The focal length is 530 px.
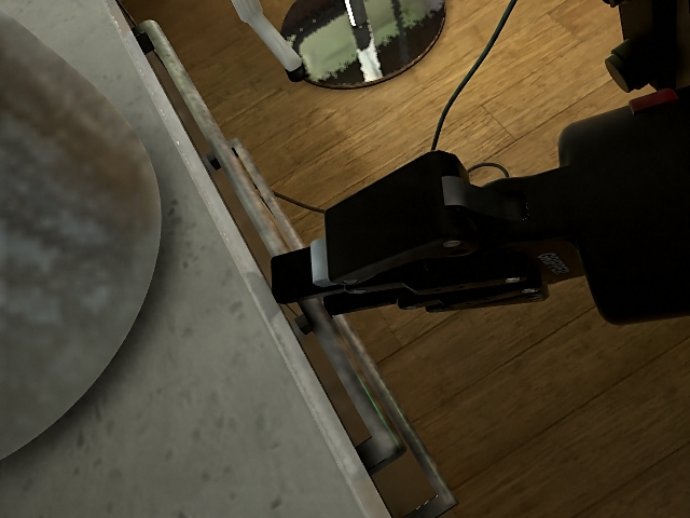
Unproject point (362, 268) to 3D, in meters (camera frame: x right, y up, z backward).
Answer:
(0.006, -0.003, -0.173)

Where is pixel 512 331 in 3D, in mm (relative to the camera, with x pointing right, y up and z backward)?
(336, -146, -1059)

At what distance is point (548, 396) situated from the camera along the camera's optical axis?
99.3cm

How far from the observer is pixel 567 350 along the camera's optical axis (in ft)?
3.345

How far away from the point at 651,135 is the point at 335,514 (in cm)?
14.0

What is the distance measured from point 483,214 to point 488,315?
0.966m

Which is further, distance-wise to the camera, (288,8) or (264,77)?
(288,8)

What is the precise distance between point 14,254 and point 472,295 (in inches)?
6.43

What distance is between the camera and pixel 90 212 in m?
0.148

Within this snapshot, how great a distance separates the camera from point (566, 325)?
1.040m

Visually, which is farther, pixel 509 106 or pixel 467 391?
pixel 509 106

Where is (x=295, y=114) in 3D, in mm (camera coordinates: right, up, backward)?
(-133, 392, -1439)

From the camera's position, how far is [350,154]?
4.391 ft

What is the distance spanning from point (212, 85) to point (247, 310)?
1531 millimetres

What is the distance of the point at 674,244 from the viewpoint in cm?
15.0

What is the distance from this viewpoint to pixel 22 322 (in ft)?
0.441

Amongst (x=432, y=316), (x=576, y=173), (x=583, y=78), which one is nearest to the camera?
(x=576, y=173)

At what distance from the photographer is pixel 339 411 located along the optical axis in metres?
0.358

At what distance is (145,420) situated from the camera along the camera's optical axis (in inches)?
6.53

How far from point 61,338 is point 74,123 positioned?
0.060m

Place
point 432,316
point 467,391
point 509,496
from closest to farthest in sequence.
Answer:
1. point 509,496
2. point 467,391
3. point 432,316

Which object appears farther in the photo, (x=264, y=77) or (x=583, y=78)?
(x=264, y=77)

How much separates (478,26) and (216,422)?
1.480 meters
